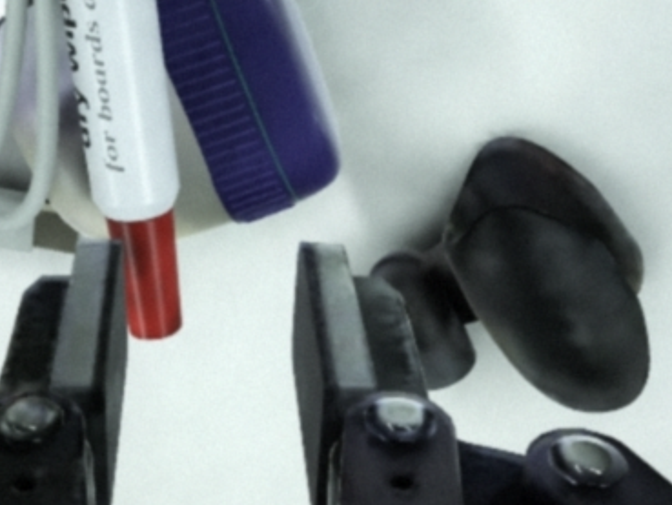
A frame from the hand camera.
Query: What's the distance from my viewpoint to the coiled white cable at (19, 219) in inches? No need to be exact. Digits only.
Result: 10
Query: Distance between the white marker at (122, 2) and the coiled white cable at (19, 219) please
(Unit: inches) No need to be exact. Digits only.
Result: 3
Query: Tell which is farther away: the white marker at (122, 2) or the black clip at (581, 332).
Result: black clip
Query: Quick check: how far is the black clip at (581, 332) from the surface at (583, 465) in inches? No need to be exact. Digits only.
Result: 6
